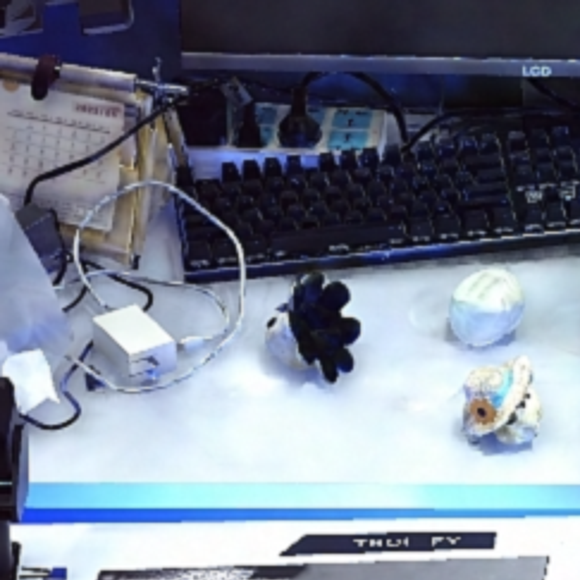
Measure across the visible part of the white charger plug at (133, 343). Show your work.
Actual size ≈ 5.1 cm
Endpoints: (113, 364), (156, 322)
Size in pixels = sqrt((156 - 113)^2 + (364 - 322)^2) = 60 px
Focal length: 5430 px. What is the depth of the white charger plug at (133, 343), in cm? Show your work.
Distance from the camera = focal length * actual size / size in pixels = 5430 * 5.1 / 60 = 461.5 cm
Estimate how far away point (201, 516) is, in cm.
510.1
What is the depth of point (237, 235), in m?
4.618
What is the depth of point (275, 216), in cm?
463.7
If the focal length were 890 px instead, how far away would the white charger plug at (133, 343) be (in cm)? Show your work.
Distance from the camera = focal length * actual size / size in pixels = 890 * 5.1 / 60 = 75.7 cm
